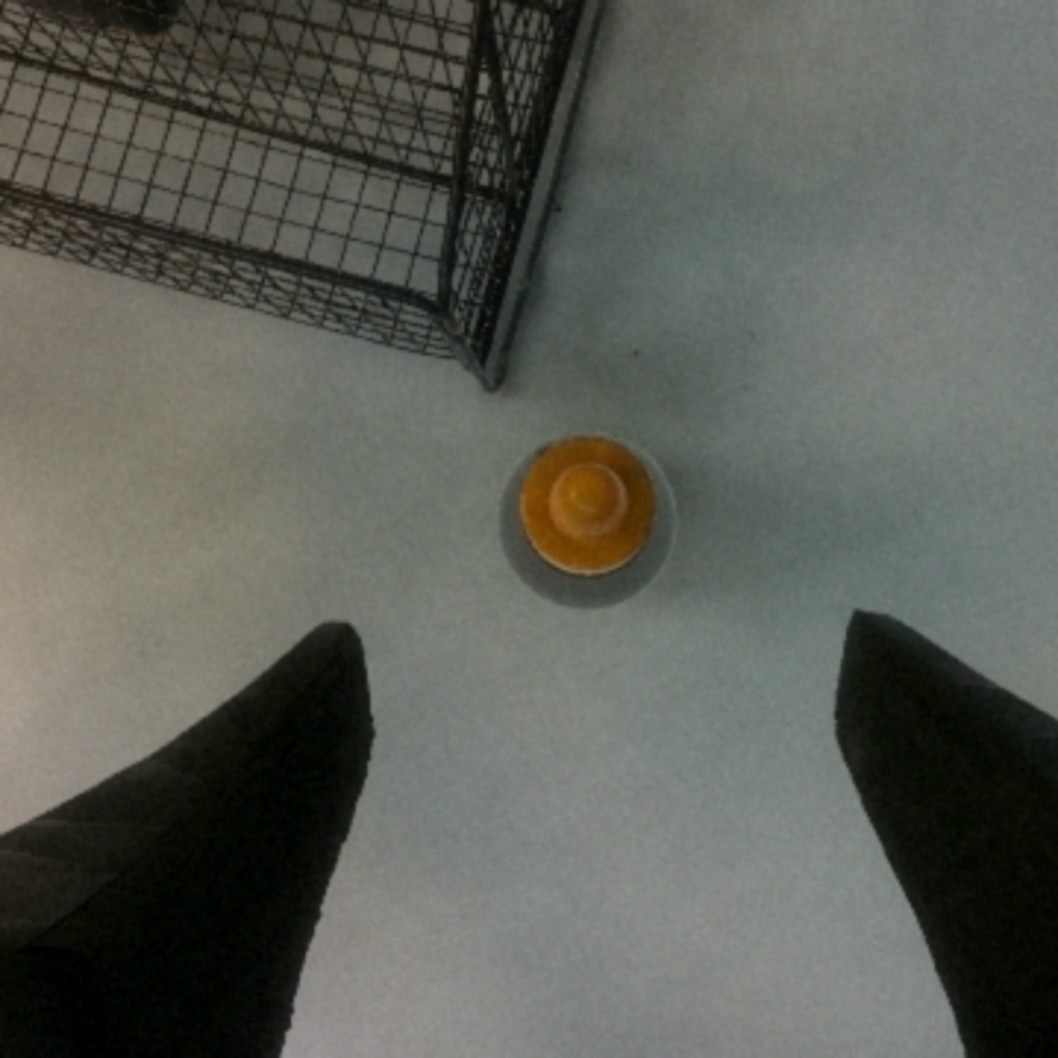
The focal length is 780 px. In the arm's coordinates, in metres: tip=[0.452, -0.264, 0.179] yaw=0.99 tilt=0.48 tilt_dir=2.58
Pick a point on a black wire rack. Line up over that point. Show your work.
Black wire rack: pixel (568, 148)
Going straight down, the gripper lands at: (591, 601)
Error right in the picture ~ -0.007 m
Error up in the picture ~ 0.191 m
Picture right, in the arm's axes = (cos(yaw), sin(yaw)) = (cos(0.99), sin(0.99)) = (0.549, 0.836)
Picture up, in the arm's axes = (-sin(yaw), cos(yaw)) = (-0.836, 0.549)
Move = error right * picture right + error up * picture up = -0.007 * (0.549, 0.836) + 0.191 * (-0.836, 0.549) = (-0.164, 0.099) m
Goal = tip + move = (0.452, -0.264) + (-0.164, 0.099) = (0.288, -0.165) m
Distance to move = sqrt((-0.164)**2 + 0.099**2) = 0.192 m
Lined up already (within 0.02 m)? 0.192 >= 0.02, so no
